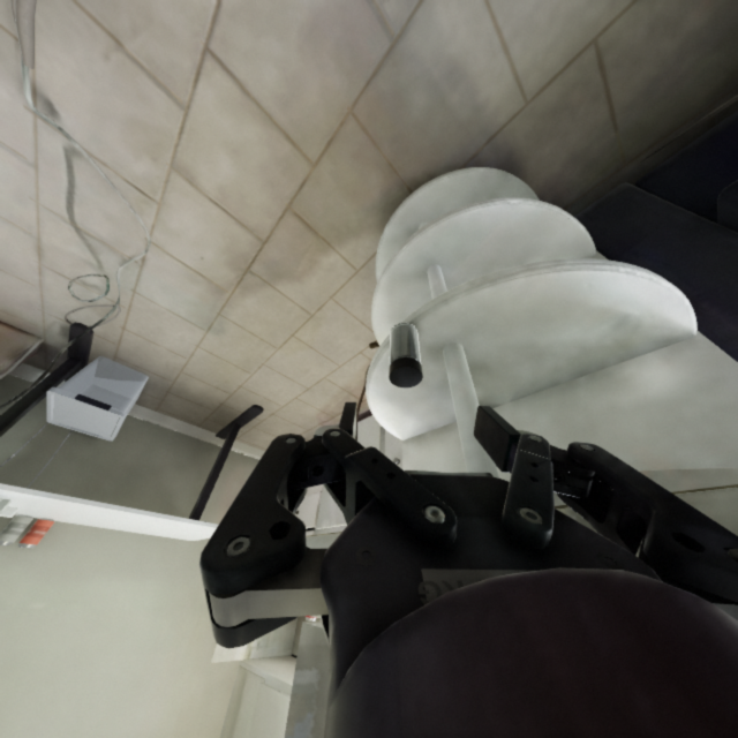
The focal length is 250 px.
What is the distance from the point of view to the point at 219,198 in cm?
79.9

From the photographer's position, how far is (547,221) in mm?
496

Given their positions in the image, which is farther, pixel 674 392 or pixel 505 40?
pixel 505 40

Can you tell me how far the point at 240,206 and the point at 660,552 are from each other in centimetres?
106.6

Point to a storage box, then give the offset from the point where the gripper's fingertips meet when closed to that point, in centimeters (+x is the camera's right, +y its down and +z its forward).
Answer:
[105,392], offset (-145.7, 9.9, 118.4)

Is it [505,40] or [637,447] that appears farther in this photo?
[505,40]

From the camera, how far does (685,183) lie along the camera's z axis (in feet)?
1.99

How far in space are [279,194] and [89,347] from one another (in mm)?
1415

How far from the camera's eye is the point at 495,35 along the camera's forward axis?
0.54m

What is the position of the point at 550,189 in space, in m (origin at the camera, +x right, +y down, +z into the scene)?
(0.532, -0.526, 0.732)

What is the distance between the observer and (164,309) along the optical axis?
114.6 centimetres

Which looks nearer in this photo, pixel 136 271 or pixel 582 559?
pixel 582 559

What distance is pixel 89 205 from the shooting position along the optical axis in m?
0.84

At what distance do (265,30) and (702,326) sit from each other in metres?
1.07

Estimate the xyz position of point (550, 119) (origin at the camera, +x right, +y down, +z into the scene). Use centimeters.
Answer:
(45.5, -62.6, 62.6)

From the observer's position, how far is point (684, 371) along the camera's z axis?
13.85 inches

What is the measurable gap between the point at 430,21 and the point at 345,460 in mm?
897

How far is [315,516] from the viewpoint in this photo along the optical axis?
58.18 inches
